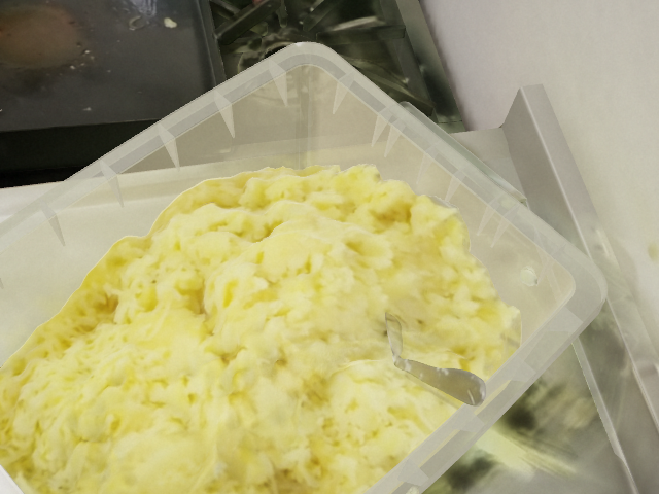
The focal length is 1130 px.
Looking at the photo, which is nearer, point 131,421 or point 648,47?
point 131,421

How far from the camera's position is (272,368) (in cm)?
72.2

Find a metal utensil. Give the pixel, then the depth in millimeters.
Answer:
(454, 382), 667 millimeters

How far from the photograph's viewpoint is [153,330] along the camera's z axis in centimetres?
76.2

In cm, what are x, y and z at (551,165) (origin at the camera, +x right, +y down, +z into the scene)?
(18.3, -6.8, 93.8)

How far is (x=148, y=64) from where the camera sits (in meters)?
1.144

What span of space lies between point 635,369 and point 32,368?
43.2 centimetres

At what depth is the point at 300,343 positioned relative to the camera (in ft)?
2.370

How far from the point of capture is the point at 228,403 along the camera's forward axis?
0.712 metres

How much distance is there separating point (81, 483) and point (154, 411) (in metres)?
0.064

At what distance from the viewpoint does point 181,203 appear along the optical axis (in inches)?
32.90

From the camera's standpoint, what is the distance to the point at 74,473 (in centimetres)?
73.9

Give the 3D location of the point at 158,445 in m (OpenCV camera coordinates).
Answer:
(-0.110, 0.127, 0.726)

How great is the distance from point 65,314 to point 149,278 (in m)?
0.070

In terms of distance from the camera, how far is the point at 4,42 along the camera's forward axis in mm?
1143

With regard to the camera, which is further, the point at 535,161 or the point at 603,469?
the point at 535,161

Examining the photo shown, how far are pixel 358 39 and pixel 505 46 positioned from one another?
21.3cm

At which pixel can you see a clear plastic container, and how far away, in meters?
[273, 100], 0.859 meters

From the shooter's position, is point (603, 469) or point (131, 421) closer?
point (131, 421)
